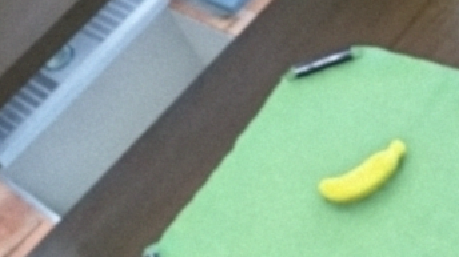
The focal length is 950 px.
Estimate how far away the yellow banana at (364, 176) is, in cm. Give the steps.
Physical size ≈ 6.5 cm
Edge pixels: (326, 198), (400, 157)
Apparent size = √((400 - 326)² + (198 - 157)²) = 85 px
Distance from the camera = focal length · physical size / apparent size = 950 · 6.5 / 85 = 72.6 cm
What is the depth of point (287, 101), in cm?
81.3
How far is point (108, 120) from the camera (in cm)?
101.4
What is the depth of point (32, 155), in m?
0.967
